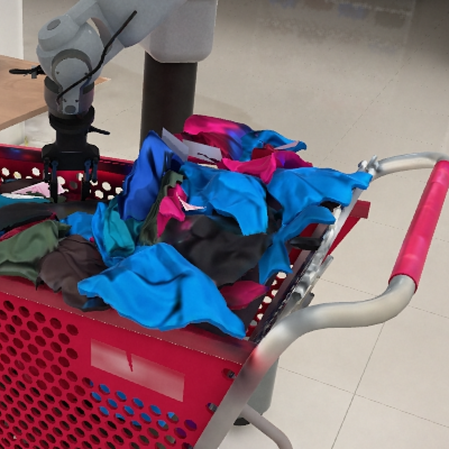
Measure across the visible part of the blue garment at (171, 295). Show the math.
Physical size ≈ 18.4 cm
Edge pixels: (116, 265), (245, 335)
Apparent size = sqrt((245 - 116)^2 + (335 - 265)^2) = 147 px
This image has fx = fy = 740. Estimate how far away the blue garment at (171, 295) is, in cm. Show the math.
Depth = focal length * physical size / apparent size = 740 * 18.4 / 147 = 92.6 cm
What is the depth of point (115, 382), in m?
1.04
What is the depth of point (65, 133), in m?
1.10
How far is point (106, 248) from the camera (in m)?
1.06
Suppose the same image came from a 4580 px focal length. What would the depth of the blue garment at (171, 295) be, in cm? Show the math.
Depth = focal length * physical size / apparent size = 4580 * 18.4 / 147 = 573.3 cm
